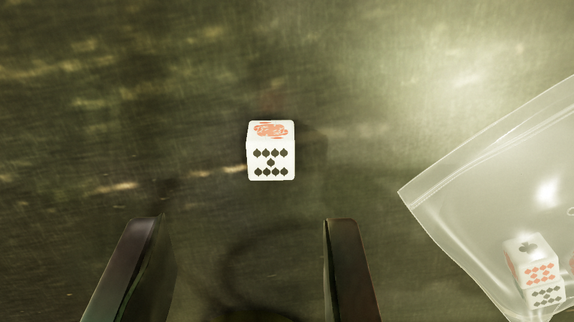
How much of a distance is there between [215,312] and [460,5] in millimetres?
175

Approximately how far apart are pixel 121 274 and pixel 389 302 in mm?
161

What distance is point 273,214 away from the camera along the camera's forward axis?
17.3 cm

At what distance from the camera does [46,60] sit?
0.136 metres

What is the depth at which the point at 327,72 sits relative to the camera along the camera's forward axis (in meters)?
0.138

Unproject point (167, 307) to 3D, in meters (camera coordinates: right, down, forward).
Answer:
(-0.026, 0.033, 0.091)

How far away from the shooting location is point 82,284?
0.197 m

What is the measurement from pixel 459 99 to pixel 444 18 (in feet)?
0.097

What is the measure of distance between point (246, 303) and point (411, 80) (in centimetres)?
13.4

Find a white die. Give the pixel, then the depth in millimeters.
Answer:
[264, 155], 135 millimeters

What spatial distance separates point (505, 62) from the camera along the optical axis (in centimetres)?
13.6

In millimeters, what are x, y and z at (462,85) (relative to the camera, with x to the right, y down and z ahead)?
(60, -26, 140)

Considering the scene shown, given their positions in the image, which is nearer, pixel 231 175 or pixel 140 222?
pixel 140 222

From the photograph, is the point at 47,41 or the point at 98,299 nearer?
the point at 98,299

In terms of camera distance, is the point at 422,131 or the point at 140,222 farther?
the point at 422,131

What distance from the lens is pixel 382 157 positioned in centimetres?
15.6

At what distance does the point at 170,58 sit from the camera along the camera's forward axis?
0.444 feet

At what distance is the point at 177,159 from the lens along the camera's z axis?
0.517 ft
